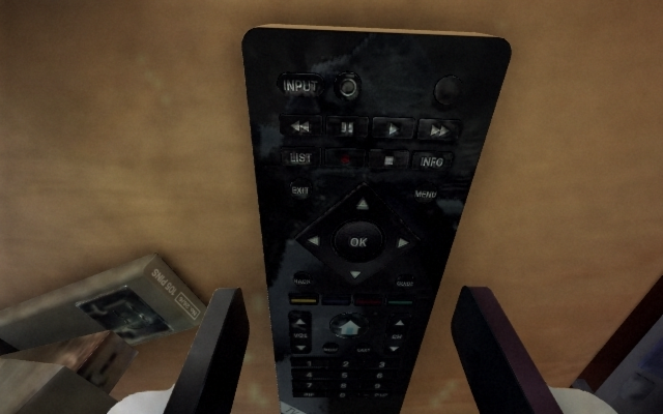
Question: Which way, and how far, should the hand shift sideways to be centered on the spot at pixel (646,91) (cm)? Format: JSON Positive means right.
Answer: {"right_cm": 8.8}

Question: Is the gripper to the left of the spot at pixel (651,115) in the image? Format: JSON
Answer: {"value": true}

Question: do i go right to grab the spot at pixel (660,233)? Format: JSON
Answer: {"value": true}

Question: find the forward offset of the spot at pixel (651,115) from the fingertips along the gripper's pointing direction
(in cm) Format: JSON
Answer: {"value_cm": 2.8}

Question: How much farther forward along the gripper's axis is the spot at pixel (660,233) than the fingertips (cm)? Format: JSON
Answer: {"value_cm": 2.8}

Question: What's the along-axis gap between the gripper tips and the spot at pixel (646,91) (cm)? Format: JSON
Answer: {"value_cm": 2.8}

